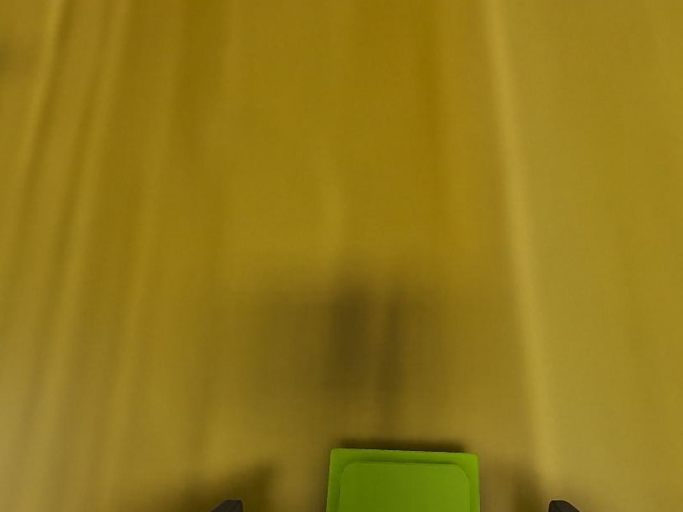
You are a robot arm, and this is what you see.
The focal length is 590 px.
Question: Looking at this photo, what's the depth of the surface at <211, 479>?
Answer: 14.4 centimeters.

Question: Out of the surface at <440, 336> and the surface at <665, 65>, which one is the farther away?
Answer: The surface at <665, 65>.

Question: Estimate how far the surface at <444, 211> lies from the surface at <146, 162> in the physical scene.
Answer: 8.8 centimeters.

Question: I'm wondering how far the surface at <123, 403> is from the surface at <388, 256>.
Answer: 7.7 centimeters.

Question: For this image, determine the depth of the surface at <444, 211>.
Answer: 16.5 centimeters.

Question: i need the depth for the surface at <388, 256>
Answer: 16.2 centimeters.

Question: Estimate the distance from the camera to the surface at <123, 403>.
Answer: 15.3 centimeters.

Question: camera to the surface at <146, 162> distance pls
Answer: 17.9 centimeters.

